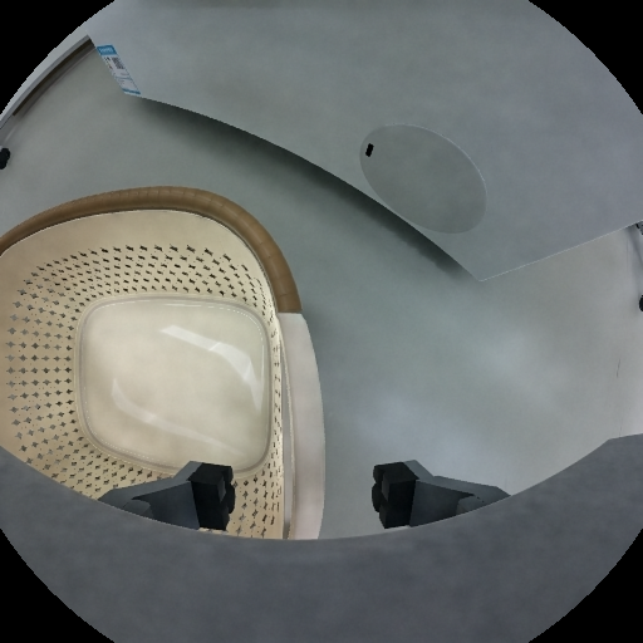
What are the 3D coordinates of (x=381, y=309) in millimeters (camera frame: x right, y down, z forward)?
(59, -12, 257)

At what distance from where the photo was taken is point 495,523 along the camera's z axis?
2.7 centimetres

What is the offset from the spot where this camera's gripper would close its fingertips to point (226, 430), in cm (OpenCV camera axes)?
(-8.3, 4.6, 14.4)

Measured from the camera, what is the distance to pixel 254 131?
0.22 metres

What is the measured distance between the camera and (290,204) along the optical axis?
0.854 feet

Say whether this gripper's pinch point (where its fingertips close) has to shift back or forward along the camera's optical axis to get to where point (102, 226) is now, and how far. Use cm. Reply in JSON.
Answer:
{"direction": "forward", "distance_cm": 3.0}

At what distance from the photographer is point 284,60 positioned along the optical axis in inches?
4.63

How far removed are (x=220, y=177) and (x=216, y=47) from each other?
15.5 centimetres

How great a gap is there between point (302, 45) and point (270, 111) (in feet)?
0.29

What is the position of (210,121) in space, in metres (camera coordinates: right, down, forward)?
(-0.152, -0.275, 0.265)

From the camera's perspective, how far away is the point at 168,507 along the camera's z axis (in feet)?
0.16

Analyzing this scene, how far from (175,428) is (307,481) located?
0.21 meters

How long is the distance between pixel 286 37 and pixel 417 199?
160mm

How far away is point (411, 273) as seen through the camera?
0.26 m

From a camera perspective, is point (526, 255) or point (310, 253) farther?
point (310, 253)

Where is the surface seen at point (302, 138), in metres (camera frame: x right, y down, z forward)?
(-0.018, -0.167, 0.200)

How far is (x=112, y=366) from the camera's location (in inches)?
8.51

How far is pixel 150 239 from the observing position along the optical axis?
0.13m

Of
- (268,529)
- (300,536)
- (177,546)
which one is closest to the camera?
(177,546)

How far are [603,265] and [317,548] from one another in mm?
673

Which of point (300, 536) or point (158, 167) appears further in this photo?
point (158, 167)

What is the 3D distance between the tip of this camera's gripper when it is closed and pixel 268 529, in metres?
0.10

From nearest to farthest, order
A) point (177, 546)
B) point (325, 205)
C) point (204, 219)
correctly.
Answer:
point (177, 546) → point (204, 219) → point (325, 205)

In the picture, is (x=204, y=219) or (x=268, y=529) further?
(x=268, y=529)

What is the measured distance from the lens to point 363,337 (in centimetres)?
25.2

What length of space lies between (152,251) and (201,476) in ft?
0.49

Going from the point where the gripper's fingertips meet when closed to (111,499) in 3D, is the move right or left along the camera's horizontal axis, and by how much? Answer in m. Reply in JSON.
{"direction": "left", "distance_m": 0.043}
